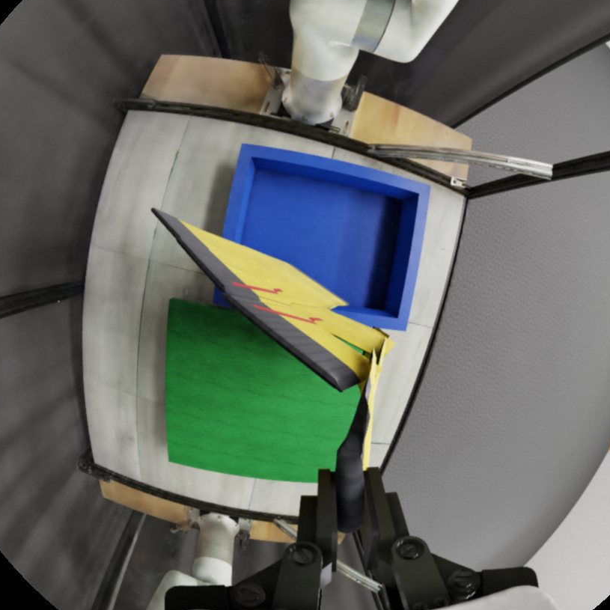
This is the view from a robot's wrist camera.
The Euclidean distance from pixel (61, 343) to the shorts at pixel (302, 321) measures 73 cm.
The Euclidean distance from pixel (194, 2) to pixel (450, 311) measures 174 cm.
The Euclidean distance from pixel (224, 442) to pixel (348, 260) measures 44 cm.
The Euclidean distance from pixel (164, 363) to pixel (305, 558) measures 57 cm.
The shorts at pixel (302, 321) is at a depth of 19 cm.
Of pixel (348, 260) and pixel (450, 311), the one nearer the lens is pixel (348, 260).
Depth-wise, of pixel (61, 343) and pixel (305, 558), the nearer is pixel (305, 558).
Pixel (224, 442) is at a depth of 52 cm.
